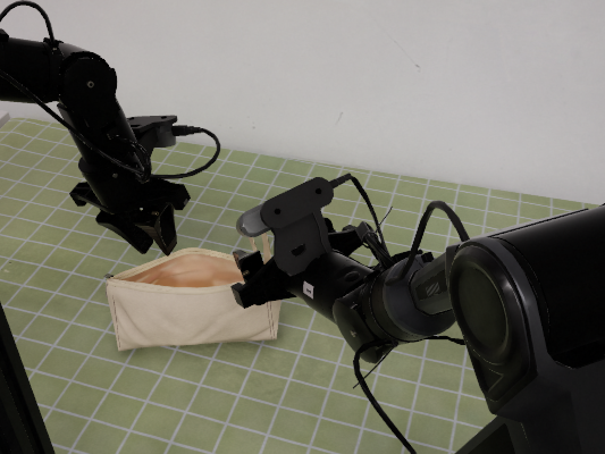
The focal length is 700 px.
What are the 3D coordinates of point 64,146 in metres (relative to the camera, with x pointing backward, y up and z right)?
(-1.188, 0.136, -0.404)

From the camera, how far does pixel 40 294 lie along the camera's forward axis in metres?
0.92

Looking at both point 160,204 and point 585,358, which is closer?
point 585,358

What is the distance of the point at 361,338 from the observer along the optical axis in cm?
54.3

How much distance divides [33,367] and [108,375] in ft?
0.30

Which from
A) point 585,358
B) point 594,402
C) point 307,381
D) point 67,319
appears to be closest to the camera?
point 594,402

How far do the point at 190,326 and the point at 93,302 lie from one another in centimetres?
17.9

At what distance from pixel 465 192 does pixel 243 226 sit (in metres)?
0.58

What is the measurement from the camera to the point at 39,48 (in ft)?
2.06

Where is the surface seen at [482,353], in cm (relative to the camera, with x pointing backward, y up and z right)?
(-32.3, -5.9, 8.4)

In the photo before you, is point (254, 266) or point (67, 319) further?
point (67, 319)

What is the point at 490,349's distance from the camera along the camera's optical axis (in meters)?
0.32

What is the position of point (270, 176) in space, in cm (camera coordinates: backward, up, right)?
(-113.4, 8.2, -5.2)

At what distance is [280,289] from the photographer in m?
0.69

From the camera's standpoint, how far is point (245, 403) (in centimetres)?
79.1

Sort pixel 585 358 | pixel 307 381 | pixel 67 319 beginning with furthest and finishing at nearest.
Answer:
pixel 67 319 > pixel 307 381 > pixel 585 358

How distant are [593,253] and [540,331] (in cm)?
4.4

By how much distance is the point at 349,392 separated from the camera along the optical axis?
806 millimetres

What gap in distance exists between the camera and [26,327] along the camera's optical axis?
0.87 m

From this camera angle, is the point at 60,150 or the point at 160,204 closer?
the point at 160,204

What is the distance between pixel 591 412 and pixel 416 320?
0.17m

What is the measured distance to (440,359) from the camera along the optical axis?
2.776 feet

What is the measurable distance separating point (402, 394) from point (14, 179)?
0.70 m
